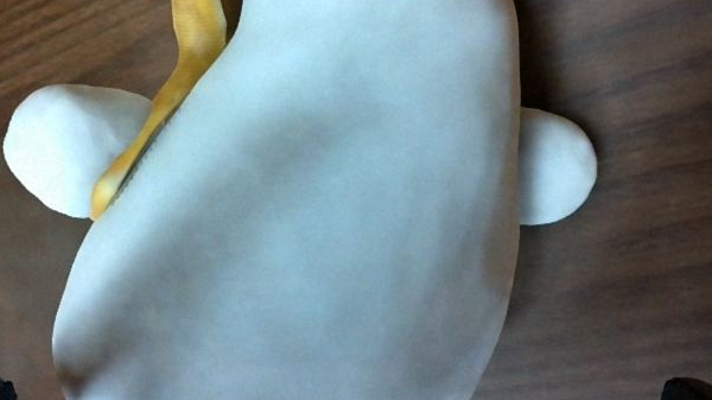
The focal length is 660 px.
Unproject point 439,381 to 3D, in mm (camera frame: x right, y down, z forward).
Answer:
(12, 26, 94)

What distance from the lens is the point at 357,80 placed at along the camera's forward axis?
94mm

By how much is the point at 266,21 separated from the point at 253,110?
0.058ft

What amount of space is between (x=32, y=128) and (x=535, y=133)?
0.086 meters

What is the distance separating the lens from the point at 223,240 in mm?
86

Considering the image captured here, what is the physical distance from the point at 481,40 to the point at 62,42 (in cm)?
12.5

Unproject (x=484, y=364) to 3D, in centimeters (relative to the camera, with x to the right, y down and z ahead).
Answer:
(2.2, 2.8, 11.3)

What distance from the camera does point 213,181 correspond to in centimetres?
9.0

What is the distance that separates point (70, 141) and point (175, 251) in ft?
0.082

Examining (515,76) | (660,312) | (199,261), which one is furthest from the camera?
(660,312)

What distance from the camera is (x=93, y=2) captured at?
0.168 m

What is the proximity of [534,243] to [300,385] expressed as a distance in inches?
3.10

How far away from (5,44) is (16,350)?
0.290ft

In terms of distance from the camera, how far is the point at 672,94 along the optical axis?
0.127 meters

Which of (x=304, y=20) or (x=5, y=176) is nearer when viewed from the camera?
(x=304, y=20)

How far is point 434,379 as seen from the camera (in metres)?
0.093

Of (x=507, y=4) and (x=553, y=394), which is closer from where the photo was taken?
(x=507, y=4)

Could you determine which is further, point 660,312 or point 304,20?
point 660,312

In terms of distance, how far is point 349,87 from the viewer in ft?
0.306

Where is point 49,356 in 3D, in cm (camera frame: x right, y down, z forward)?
(-7.2, 3.7, 15.3)

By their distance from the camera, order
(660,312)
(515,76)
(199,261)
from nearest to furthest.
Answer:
(199,261), (515,76), (660,312)

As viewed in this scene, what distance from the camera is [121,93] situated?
0.339ft

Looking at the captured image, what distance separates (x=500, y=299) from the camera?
0.348ft
